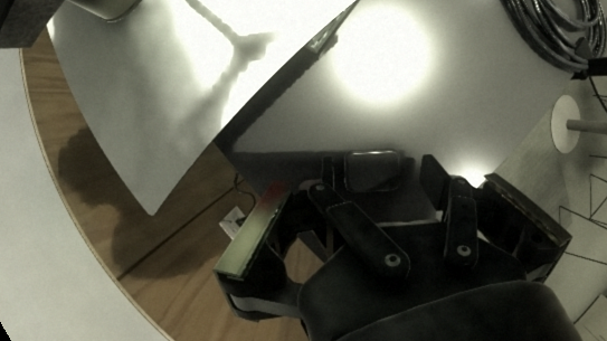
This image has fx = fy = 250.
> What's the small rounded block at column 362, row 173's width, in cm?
4.2 centimetres
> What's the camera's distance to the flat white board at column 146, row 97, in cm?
12.9 centimetres
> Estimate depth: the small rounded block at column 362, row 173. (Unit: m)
0.179 metres
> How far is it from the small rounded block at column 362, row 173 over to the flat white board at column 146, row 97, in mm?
157 millimetres
